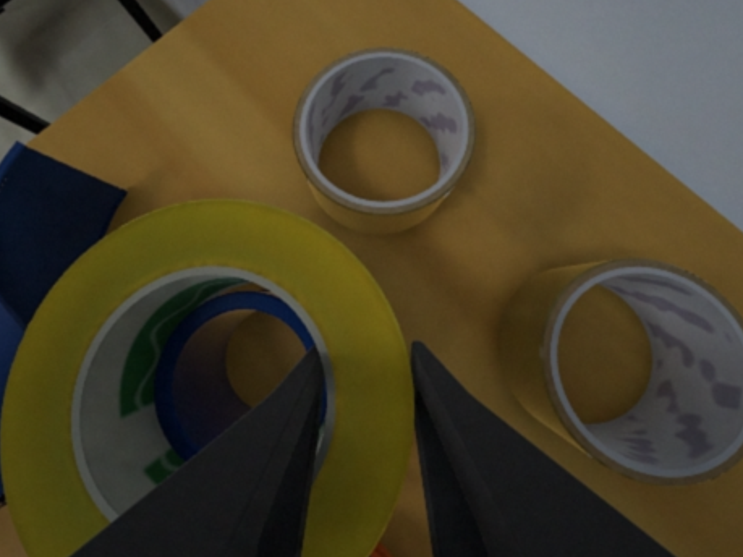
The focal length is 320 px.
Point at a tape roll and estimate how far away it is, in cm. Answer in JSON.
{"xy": [661, 434], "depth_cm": 14.5}
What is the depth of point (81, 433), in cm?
9.7
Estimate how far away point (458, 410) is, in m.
0.064
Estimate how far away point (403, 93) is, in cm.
18.6
